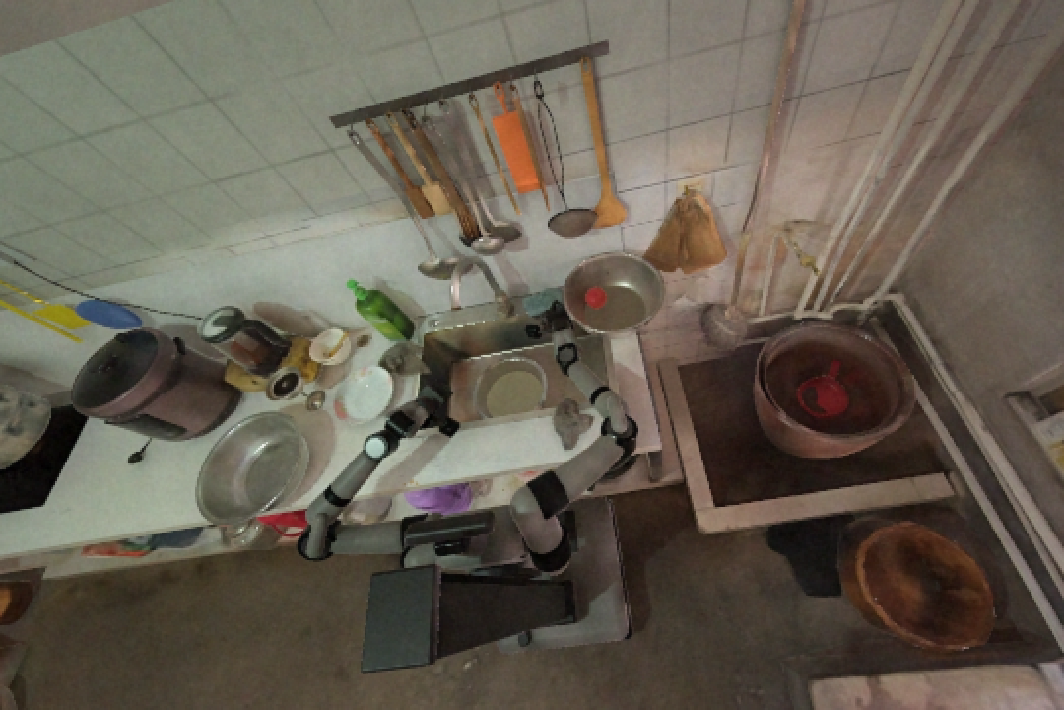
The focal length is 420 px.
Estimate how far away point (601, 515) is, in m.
1.602
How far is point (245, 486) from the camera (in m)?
1.280
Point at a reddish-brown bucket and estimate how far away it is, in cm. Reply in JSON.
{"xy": [877, 399], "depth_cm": 155.2}
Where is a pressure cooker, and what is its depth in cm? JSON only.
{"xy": [142, 363], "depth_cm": 120.0}
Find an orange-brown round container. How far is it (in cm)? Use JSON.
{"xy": [889, 565], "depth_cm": 146.9}
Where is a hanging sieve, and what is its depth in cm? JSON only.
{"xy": [566, 227], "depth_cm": 111.6}
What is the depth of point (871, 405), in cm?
154.6
